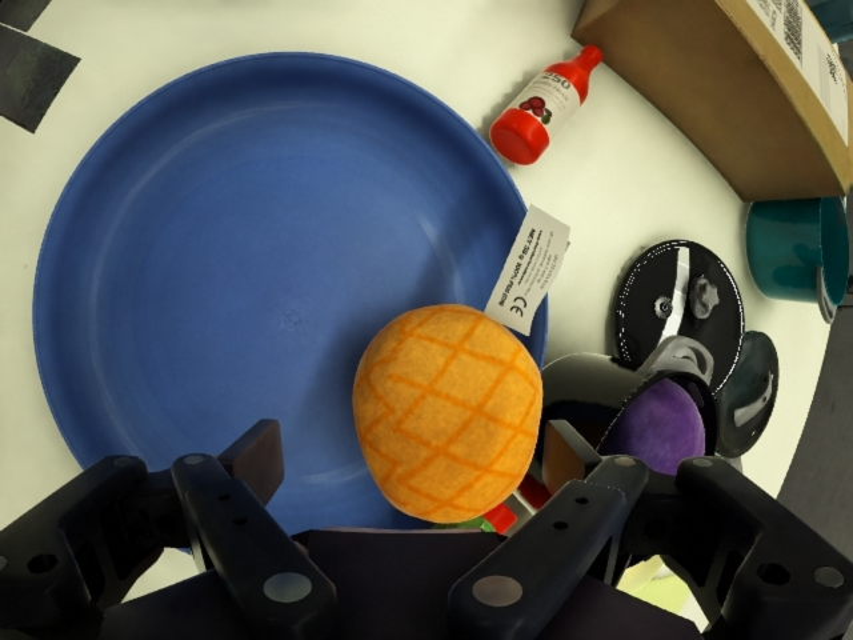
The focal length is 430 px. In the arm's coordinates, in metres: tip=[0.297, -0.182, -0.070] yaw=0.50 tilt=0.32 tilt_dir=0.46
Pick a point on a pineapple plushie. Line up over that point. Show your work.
Pineapple plushie: pixel (476, 383)
Spot straight below the gripper: (403, 429)
Offset right in the picture ≈ 0.026 m
Offset up in the picture ≈ 0.018 m
Picture right, in the arm's axes = (cos(yaw), sin(yaw)) = (cos(0.50), sin(0.50)) = (0.878, 0.479)
Picture up, in the arm's axes = (-sin(yaw), cos(yaw)) = (-0.479, 0.878)
Move = offset right × picture right + offset up × picture up = 0.026 × (0.878, 0.479) + 0.018 × (-0.479, 0.878) = (0.014, 0.028) m
New position = tip + move = (0.297, -0.182) + (0.014, 0.028) = (0.311, -0.154) m
Length of the move = √(0.014² + 0.028²) = 0.031 m
Lined up before moving (within 0.02 m)? 0.031 ≥ 0.02, so no
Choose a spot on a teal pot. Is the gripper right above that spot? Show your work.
Teal pot: pixel (813, 270)
Spot straight below the gripper: (403, 429)
Offset right in the picture ≈ 0.347 m
Offset up in the picture ≈ 0.074 m
Picture right, in the arm's axes = (cos(yaw), sin(yaw)) = (cos(0.50), sin(0.50)) = (0.878, 0.479)
Picture up, in the arm's axes = (-sin(yaw), cos(yaw)) = (-0.479, 0.878)
Move = offset right × picture right + offset up × picture up = 0.347 × (0.878, 0.479) + 0.074 × (-0.479, 0.878) = (0.269, 0.231) m
New position = tip + move = (0.297, -0.182) + (0.269, 0.231) = (0.566, 0.049) m
Length of the move = √(0.269² + 0.231²) = 0.355 m
Lined up (within 0.02 m)? 0.355 ≥ 0.02, so no
